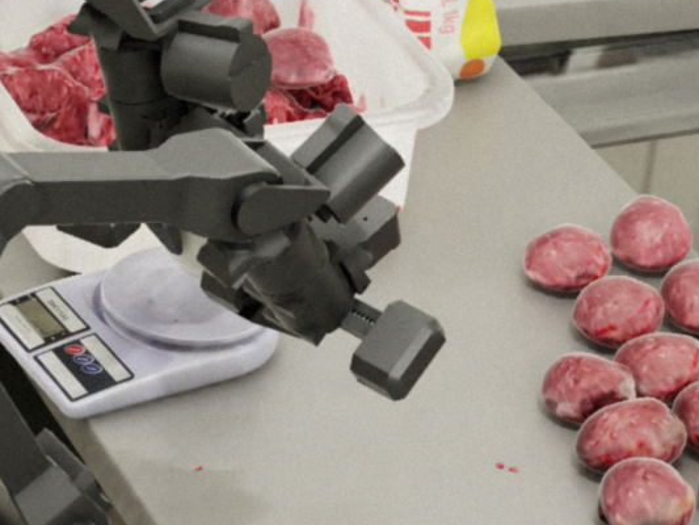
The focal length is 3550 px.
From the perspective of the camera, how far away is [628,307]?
2.850 metres

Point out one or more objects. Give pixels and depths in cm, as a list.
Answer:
- white digital kitchen scale [76, 324]: 278.0 cm

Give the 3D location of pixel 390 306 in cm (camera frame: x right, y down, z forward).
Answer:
(2.8, 3.0, 246.7)

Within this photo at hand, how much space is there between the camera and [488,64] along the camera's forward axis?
10.565 ft

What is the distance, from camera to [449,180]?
307.5 centimetres

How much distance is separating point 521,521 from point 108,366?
343 mm

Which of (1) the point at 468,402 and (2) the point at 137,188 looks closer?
(2) the point at 137,188

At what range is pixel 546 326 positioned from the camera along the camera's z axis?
9.482ft

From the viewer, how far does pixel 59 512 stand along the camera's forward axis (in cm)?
238.1

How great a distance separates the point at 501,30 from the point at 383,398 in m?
0.652

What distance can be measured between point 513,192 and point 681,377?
343 mm

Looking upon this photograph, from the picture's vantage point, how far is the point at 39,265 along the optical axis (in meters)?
2.894

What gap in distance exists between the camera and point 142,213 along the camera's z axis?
231.1 cm

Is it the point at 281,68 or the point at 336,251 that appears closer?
the point at 336,251

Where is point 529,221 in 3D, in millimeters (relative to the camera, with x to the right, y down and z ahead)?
(153, -35, 3030)

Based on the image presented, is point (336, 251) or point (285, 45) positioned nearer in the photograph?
point (336, 251)

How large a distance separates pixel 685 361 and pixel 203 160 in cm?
59.4

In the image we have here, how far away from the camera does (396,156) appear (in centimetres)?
241.4
